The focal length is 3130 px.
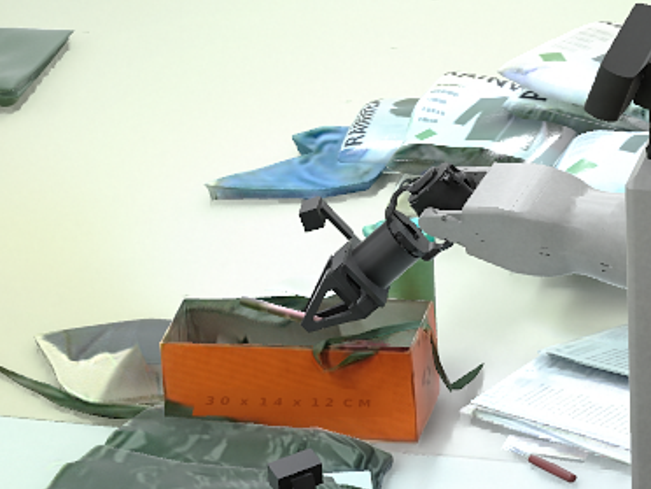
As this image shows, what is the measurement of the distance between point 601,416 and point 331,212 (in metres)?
0.413

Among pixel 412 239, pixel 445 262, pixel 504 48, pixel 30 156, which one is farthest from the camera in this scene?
pixel 504 48

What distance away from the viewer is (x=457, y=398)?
3.728 m

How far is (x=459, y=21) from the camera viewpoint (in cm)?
500.7

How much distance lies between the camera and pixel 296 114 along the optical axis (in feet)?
15.270

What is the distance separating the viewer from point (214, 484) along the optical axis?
350.1 cm

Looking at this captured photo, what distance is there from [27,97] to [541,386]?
135.7 cm

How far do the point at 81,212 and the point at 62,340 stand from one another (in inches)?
18.38

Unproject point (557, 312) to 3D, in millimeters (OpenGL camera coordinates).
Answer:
(292, -86, -3942)

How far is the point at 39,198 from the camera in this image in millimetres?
4398

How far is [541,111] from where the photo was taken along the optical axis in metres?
4.230

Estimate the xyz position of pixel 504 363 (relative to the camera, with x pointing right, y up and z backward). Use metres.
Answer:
(0.218, -0.145, -3.811)

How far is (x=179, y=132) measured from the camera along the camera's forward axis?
15.135 feet

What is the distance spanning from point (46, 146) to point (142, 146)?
0.474 ft

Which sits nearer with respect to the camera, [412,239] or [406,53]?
[412,239]

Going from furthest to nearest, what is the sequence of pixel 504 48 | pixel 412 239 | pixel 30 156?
pixel 504 48 > pixel 30 156 > pixel 412 239

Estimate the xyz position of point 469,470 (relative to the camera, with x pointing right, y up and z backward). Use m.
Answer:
(0.164, -0.256, -3.553)

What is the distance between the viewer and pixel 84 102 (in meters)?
4.755

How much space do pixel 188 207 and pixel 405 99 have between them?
39.4 centimetres

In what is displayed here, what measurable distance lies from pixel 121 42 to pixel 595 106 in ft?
8.160

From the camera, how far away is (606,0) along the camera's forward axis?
5.064 m

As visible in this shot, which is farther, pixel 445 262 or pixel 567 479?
pixel 445 262

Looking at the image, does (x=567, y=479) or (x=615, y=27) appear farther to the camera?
(x=615, y=27)
